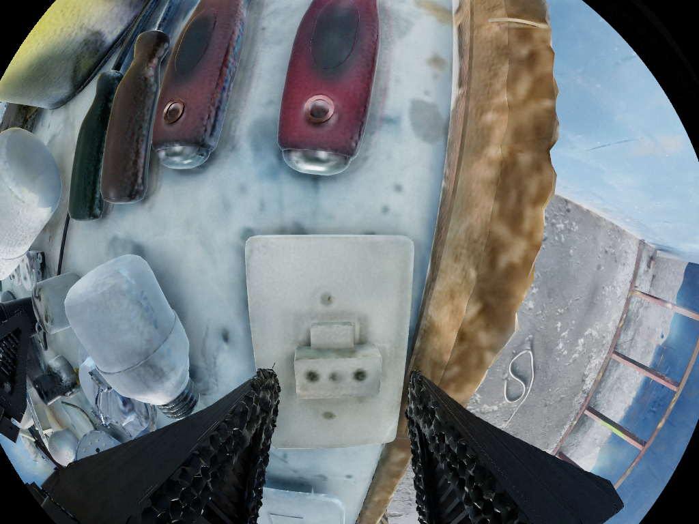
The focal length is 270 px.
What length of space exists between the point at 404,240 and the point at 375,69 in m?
0.070

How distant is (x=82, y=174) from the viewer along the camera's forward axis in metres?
0.088

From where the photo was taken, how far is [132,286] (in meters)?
0.079

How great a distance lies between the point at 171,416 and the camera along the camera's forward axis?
0.341 ft

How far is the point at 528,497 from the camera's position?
2.4 centimetres

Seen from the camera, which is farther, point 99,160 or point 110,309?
point 99,160

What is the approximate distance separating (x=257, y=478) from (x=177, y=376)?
0.197 feet

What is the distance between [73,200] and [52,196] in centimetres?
3.9

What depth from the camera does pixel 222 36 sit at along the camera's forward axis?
0.078m

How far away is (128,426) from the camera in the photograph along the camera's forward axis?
0.135 metres

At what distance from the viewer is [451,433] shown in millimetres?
51

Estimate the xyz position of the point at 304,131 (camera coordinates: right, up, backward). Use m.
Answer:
(-0.016, 0.045, -0.086)

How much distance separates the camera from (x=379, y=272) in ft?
0.353

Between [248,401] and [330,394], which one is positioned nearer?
[248,401]

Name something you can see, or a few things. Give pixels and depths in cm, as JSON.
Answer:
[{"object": "red putty knife", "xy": [345, 50], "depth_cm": 7.8}, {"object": "grey lamp socket", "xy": [50, 313], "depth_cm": 8.7}, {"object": "white bulb", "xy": [122, 297], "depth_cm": 7.4}, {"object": "brown screwdriver", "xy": [130, 179], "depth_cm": 9.1}, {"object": "cream wall plate", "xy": [345, 399], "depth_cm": 11.6}, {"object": "black stepped cylinder", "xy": [65, 377], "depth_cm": 12.0}]

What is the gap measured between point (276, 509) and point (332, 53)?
9.18 inches

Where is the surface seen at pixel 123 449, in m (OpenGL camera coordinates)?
(-0.043, -0.036, -0.030)

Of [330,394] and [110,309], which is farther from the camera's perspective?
[330,394]
